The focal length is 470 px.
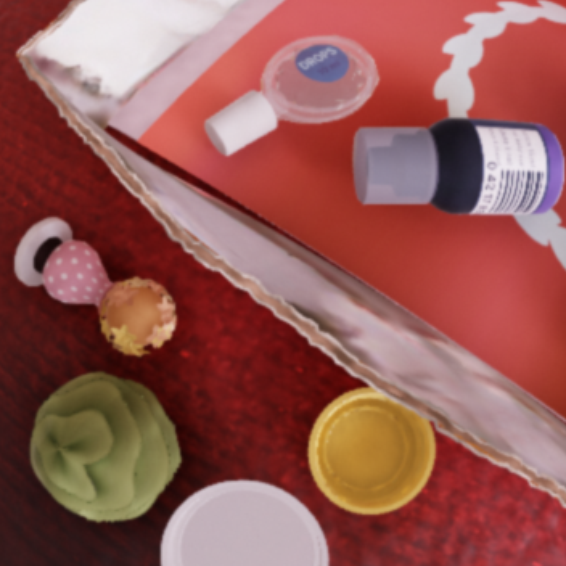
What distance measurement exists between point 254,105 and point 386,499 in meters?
0.115

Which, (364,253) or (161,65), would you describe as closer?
(364,253)

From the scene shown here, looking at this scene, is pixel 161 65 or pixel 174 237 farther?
pixel 161 65

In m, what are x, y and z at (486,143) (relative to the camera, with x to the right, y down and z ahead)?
(0.053, -0.037, 0.111)

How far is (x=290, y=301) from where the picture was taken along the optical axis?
0.092m

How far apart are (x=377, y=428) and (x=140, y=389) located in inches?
2.48

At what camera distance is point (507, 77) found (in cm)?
15.7

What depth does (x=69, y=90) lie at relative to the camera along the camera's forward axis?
0.126 meters

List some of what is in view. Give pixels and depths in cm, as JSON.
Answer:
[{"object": "dark purple bottle", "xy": [510, 161], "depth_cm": 11.1}, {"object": "green swirled ornament", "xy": [126, 451], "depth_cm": 9.6}, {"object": "yellow bottle cap", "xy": [378, 476], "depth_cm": 11.7}]

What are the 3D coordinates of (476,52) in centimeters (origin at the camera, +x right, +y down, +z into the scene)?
(7.6, -9.2, 16.1)

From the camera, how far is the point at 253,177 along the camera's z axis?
142 millimetres

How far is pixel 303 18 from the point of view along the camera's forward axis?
0.166m

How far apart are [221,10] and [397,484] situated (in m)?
0.177

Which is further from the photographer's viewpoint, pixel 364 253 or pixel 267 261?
pixel 364 253

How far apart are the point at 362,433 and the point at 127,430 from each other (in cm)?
6.1

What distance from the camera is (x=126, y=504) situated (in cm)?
9.7

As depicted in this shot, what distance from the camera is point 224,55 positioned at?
159mm

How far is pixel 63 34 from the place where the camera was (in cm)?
10.9
